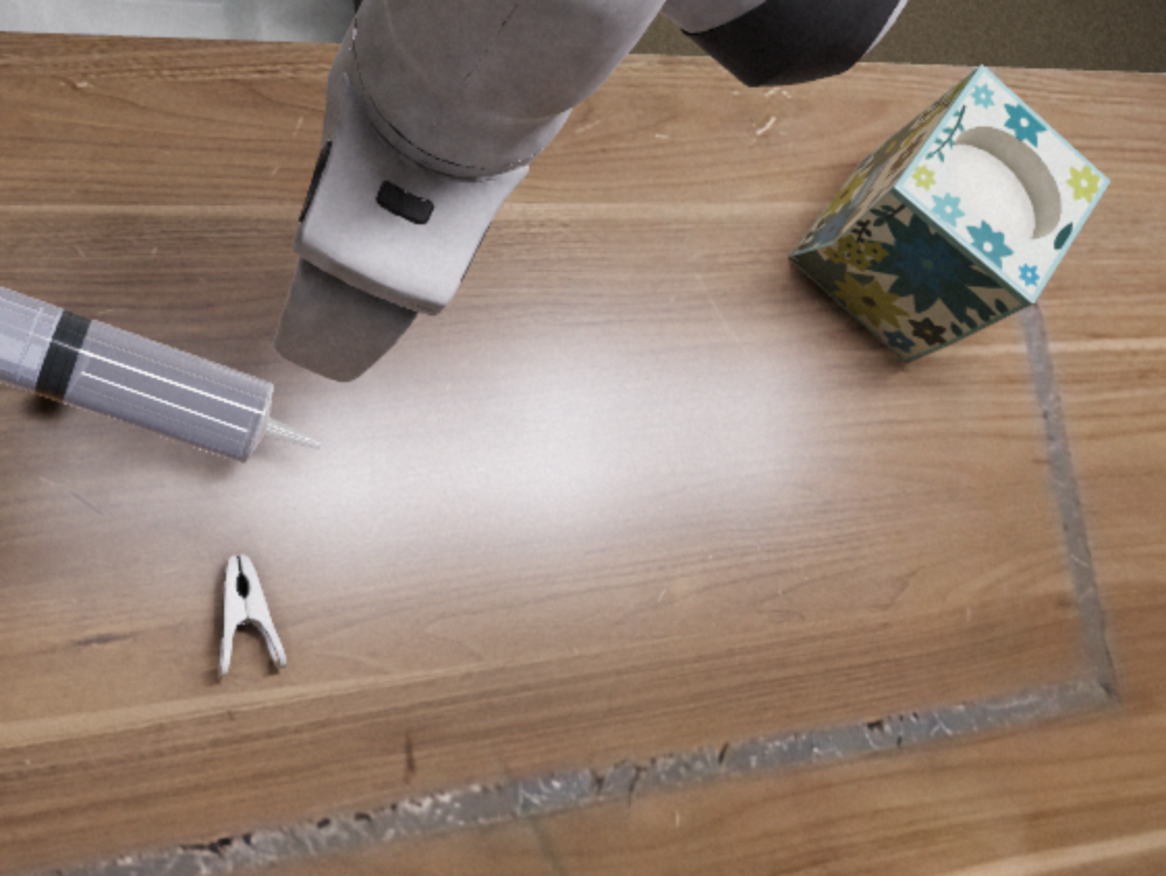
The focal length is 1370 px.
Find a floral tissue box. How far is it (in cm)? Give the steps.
Pixel: (969, 173)
Edges: (863, 325), (1045, 122)
Size in the image = √((1045 − 863)² + (325 − 122)²) = 273 px
Physical size ≈ 16.6 cm
Distance = focal length × physical size ÷ size in the image = 1370 × 16.6 ÷ 273 = 83.3 cm
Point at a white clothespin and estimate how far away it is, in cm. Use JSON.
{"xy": [231, 598], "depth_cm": 73.6}
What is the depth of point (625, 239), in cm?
87.9
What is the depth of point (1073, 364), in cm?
97.8
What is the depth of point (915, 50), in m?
2.111
